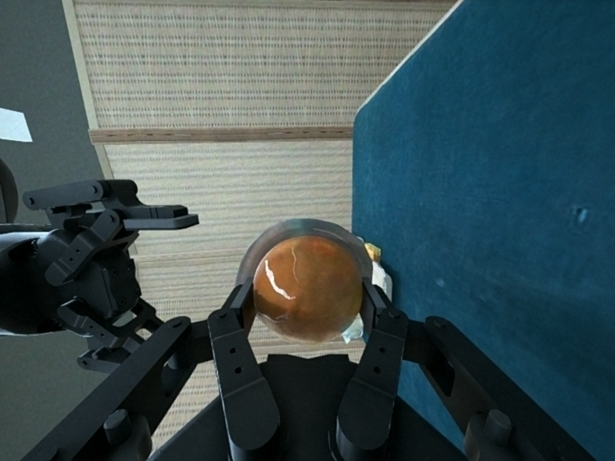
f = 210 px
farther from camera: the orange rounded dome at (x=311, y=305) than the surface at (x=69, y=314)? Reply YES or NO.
NO
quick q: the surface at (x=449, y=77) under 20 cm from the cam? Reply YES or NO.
NO
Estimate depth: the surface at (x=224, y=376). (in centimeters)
6.6 cm
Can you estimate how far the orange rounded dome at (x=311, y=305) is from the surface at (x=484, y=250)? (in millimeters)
225 mm
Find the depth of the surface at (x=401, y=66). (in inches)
15.2 in
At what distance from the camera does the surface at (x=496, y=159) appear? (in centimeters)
21.5 cm
